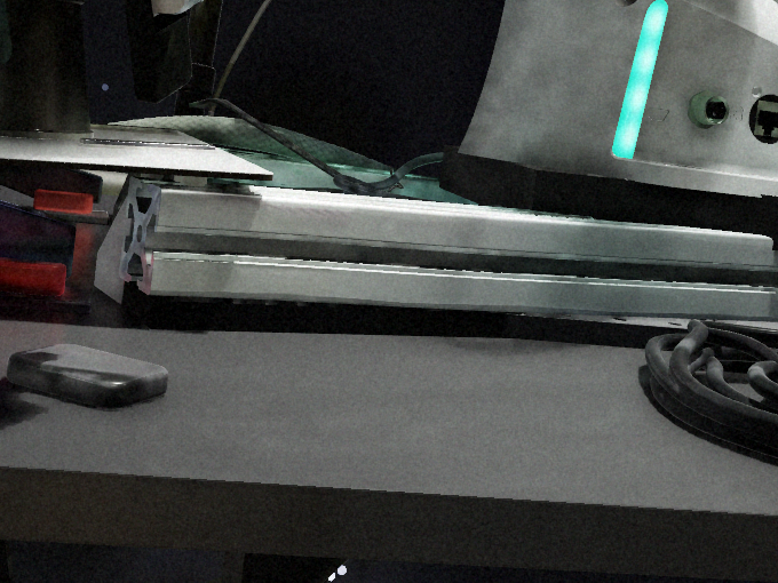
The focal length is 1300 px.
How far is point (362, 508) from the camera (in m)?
0.32
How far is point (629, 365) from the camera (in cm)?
51.1
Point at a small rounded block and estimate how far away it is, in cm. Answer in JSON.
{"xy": [121, 373], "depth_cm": 37.1}
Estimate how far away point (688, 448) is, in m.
0.39
